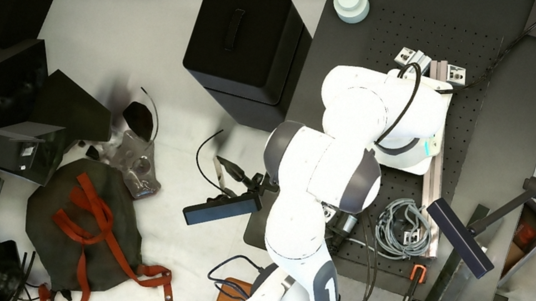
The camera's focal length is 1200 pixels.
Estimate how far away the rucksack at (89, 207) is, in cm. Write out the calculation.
True size ~ 40.6 cm
Endpoints: (79, 158), (106, 290)
Size in pixels = sqrt((106 - 79)**2 + (290 - 158)**2) = 135 px
Distance from the camera = focal length * true size / size in pixels = 1200 * 40.6 / 135 = 360.9 cm
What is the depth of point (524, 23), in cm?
280.0
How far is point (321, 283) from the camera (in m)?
2.262
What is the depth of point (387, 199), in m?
2.773
